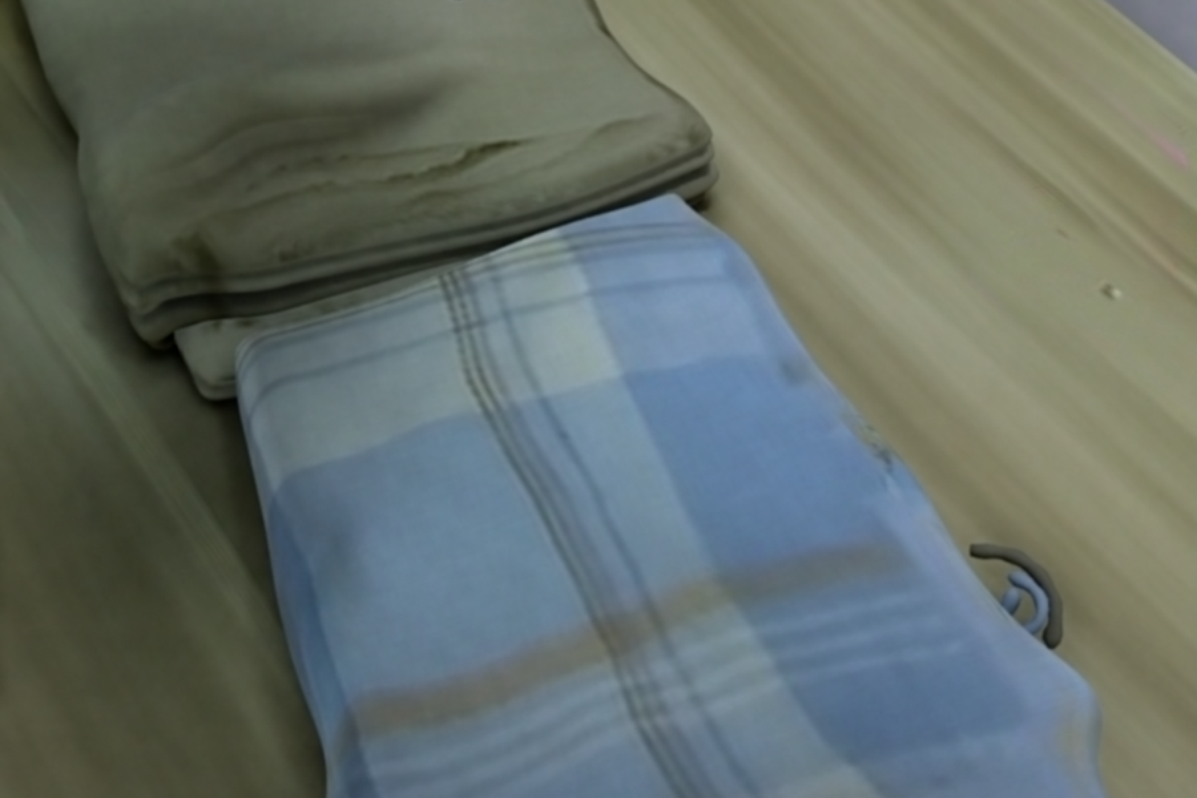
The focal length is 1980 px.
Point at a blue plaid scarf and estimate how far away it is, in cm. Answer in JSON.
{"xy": [515, 702], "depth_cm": 49.2}
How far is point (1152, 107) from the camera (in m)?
0.759
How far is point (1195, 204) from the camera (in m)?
0.723
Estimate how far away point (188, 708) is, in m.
0.549
